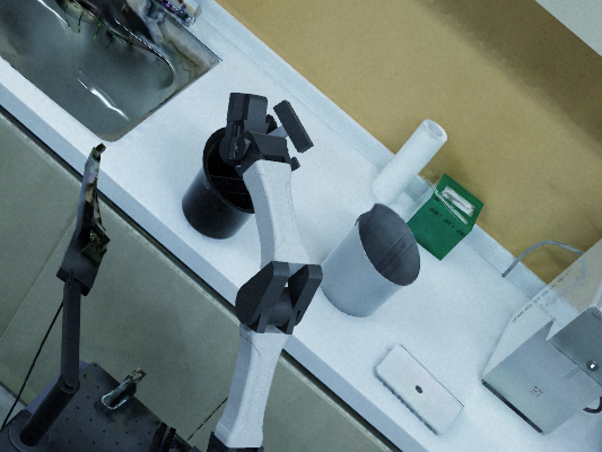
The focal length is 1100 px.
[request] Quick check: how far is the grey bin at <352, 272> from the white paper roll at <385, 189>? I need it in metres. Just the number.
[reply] 0.37
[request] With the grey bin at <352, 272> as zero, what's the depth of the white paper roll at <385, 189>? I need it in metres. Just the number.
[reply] 0.32
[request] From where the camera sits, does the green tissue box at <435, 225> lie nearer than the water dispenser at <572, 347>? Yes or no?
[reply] No.
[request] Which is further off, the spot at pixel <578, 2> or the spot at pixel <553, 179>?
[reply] spot at pixel <553, 179>
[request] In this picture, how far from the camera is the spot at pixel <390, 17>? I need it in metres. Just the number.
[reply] 2.35
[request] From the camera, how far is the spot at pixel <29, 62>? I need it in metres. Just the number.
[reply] 2.46
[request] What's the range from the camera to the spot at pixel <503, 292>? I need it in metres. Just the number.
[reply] 2.48
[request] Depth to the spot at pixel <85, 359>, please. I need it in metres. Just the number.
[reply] 2.39
